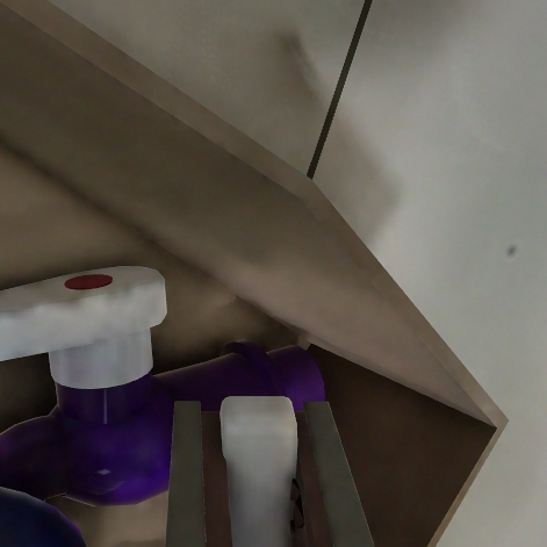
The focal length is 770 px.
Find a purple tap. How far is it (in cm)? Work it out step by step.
Location: (90, 357)
Opposite edges: (61, 276), (116, 504)
Size in the image = √((116 - 61)² + (504 - 276)²) = 235 px
True size ≈ 4.8 cm
Distance from the camera = focal length × true size / size in the image = 770 × 4.8 / 235 = 15.7 cm
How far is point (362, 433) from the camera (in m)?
0.180
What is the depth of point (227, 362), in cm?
17.7
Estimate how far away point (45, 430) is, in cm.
15.6
